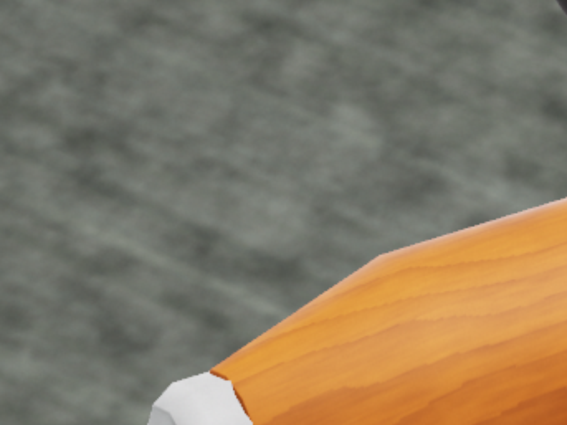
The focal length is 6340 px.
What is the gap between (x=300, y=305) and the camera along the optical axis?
2.571 metres

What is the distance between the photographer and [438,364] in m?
0.655

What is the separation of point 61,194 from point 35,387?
10.7 centimetres

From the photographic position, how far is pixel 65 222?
102.61 inches

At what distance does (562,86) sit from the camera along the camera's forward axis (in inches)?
104.42

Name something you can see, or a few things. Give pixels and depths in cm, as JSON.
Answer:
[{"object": "orange tapered cylinder", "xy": [466, 382], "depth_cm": 65.5}]

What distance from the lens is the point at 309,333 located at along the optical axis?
658mm

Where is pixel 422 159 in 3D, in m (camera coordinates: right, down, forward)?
(0.058, -0.022, 2.625)

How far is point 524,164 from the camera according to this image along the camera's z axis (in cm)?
262.2

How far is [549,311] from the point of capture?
2.165ft

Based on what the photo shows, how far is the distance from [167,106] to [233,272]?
0.325 ft

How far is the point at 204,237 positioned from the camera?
8.525 feet

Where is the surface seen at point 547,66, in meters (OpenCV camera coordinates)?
(0.111, -0.061, 2.660)

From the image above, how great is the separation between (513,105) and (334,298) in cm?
198.6
